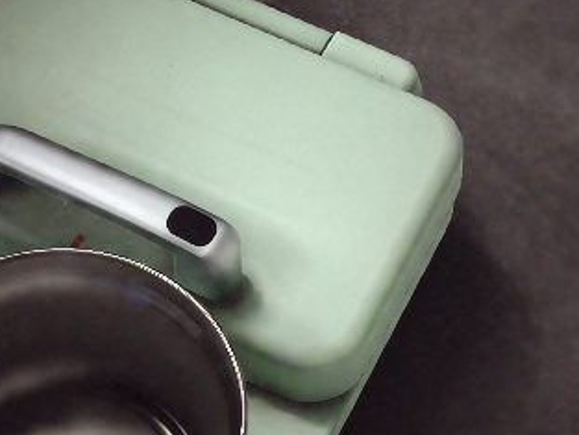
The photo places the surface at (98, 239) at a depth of 1046 mm.
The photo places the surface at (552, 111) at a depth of 1211 mm.
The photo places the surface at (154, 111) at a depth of 1086 mm.
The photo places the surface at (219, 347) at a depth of 971 mm.
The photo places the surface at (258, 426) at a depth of 1039 mm.
